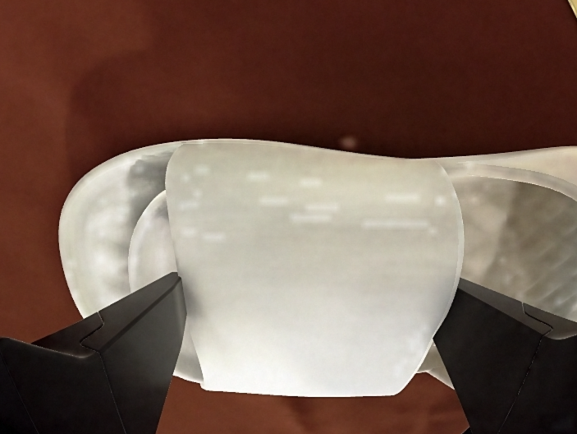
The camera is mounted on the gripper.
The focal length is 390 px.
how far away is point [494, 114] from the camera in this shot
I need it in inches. 5.9 in
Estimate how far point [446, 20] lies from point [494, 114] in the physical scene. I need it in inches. 1.8 in
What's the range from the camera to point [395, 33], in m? 0.132 m
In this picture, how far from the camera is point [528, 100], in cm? 15.0 cm
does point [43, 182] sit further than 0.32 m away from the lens no
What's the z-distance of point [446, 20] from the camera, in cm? 13.3 cm
